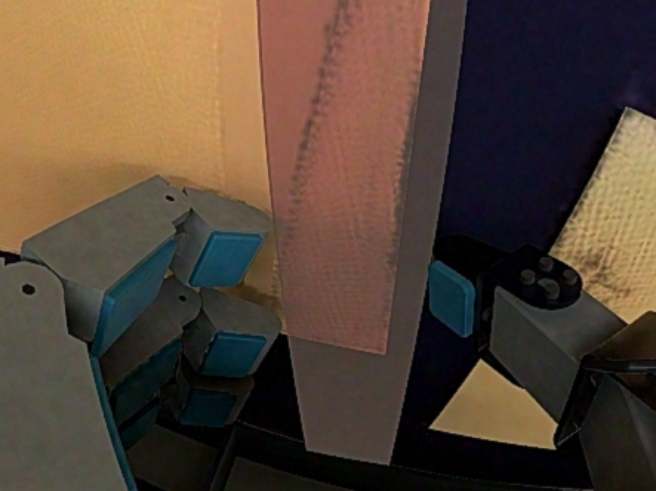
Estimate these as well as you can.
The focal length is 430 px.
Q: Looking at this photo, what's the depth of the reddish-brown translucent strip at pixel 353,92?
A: ~10.9 cm
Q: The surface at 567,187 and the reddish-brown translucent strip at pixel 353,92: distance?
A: ~8.0 cm
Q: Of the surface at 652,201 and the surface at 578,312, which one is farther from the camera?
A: The surface at 652,201
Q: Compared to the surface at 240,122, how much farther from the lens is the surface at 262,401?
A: ~12.4 cm
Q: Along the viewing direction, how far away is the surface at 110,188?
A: ~17.4 cm
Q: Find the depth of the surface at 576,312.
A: ~9.4 cm
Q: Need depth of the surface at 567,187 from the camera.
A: ~12.8 cm
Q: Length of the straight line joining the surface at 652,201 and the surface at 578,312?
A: ~6.2 cm
